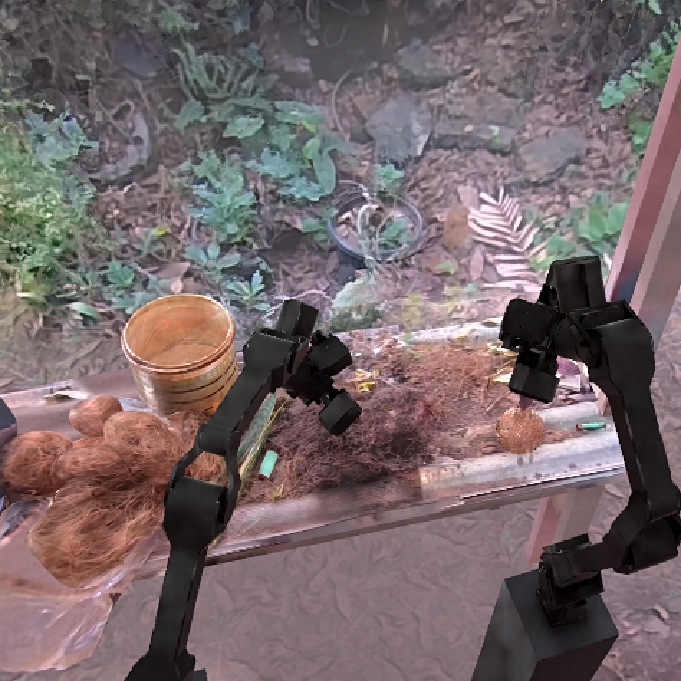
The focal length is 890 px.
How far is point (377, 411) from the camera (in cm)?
155.5
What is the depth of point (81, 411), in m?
1.44
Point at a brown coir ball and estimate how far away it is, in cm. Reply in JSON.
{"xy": [525, 431], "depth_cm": 154.0}
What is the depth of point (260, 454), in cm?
154.1
